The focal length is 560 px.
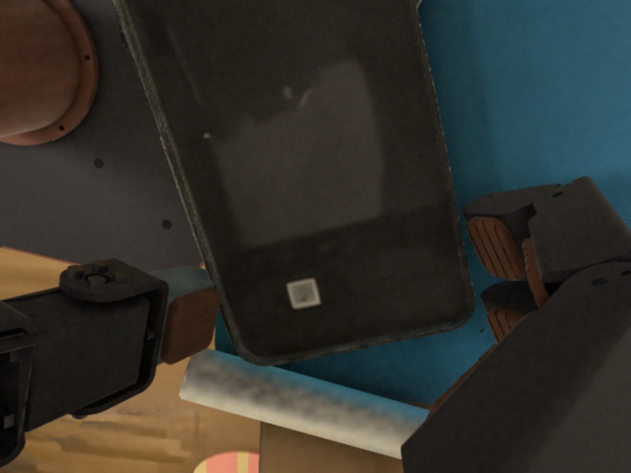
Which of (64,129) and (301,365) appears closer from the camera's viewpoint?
(301,365)

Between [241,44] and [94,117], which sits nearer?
[241,44]

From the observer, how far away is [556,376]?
7.2cm

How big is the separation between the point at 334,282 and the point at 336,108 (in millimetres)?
49

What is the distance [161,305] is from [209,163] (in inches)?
1.57

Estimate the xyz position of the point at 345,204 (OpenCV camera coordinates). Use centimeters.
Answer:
(0.8, -0.9, 15.4)

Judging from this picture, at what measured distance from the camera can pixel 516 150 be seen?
18.4 cm

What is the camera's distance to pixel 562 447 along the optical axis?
6.5 centimetres

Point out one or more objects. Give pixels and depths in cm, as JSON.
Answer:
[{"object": "long slim cylinder", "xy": [383, 422], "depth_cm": 19.6}]

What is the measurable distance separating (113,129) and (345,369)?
0.554m

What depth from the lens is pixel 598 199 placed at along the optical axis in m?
0.115

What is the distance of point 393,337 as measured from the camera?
0.164 meters

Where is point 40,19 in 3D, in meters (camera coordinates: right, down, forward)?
(-0.283, -0.224, 0.580)

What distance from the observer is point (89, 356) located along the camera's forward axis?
0.407ft

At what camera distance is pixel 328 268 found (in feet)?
0.525

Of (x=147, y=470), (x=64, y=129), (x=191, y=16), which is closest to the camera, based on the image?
(x=191, y=16)

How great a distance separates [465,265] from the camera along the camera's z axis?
15.6cm

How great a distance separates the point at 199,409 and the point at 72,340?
1051 mm
